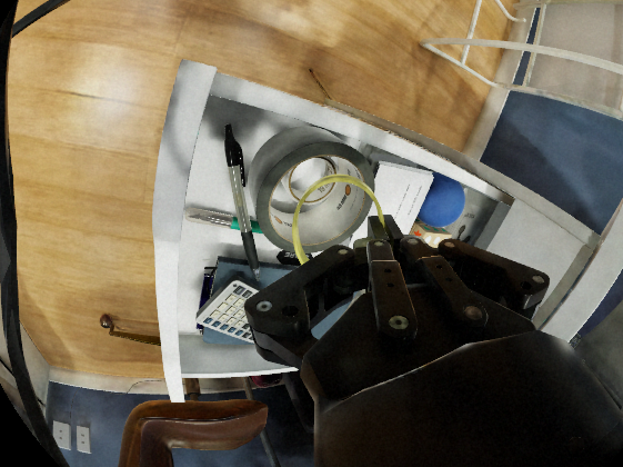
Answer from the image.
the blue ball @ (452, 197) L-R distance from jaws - right 9.9 cm
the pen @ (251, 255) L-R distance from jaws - left 10.1 cm
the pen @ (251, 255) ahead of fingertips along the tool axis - 3.8 cm
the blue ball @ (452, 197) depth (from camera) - 25.8 cm
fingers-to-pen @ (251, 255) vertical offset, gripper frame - down 4.4 cm
